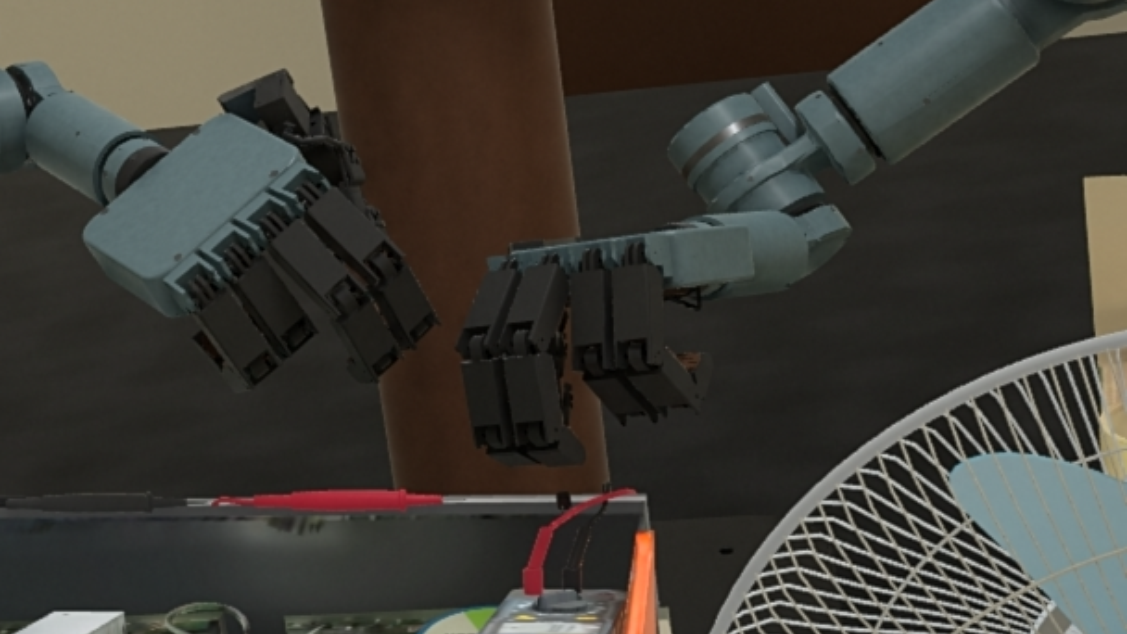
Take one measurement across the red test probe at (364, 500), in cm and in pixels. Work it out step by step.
Actual size: about 10.6 cm
Edge pixels: (254, 500), (443, 500)
Size in the image = 443 - 254 = 189 px
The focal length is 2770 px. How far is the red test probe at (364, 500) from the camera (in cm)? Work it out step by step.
Distance from the camera = focal length * actual size / size in the image = 2770 * 10.6 / 189 = 155.4 cm
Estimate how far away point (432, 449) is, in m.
1.96
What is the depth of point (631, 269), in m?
1.42
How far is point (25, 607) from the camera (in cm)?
161.0
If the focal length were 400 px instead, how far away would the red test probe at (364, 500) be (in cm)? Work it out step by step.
Distance from the camera = focal length * actual size / size in the image = 400 * 10.6 / 189 = 22.4 cm
